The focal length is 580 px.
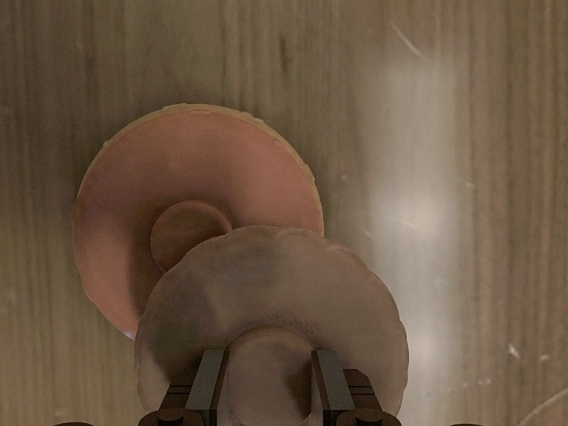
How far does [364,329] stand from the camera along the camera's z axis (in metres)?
0.15

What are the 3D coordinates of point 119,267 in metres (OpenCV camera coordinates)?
(-0.055, 0.018, 0.192)

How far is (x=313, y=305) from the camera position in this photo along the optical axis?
153 mm

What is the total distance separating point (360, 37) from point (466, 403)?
150 mm

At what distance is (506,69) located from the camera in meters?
0.22

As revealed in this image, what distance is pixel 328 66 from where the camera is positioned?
22.2cm

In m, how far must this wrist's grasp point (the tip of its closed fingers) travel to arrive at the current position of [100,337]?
0.11

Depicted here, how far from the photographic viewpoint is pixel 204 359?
0.471ft

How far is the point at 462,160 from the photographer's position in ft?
0.74

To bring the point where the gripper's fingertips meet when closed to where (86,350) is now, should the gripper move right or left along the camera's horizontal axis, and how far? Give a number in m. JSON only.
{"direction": "left", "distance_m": 0.076}

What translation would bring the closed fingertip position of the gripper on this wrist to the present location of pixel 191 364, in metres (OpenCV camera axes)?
(-0.021, -0.006, 0.007)

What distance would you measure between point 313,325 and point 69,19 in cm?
15.1

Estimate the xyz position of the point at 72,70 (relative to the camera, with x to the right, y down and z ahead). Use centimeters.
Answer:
(-8.1, -5.5, 22.0)

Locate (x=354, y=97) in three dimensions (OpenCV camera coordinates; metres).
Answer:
(0.027, -0.044, 0.223)

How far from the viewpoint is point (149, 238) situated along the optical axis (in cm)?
19.1

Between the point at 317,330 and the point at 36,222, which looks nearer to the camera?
the point at 317,330

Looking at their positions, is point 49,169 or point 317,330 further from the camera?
point 49,169

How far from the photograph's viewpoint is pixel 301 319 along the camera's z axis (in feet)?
0.50

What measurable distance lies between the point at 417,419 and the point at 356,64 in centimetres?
14.2

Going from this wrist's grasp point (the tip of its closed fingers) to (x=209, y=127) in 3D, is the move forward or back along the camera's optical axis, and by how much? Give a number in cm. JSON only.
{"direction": "forward", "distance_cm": 4.1}

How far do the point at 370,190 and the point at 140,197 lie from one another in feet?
0.29

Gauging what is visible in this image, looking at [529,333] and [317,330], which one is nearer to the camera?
[317,330]

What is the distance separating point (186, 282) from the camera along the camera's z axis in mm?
153

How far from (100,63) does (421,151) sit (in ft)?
0.42

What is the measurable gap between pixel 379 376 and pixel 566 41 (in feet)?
0.49
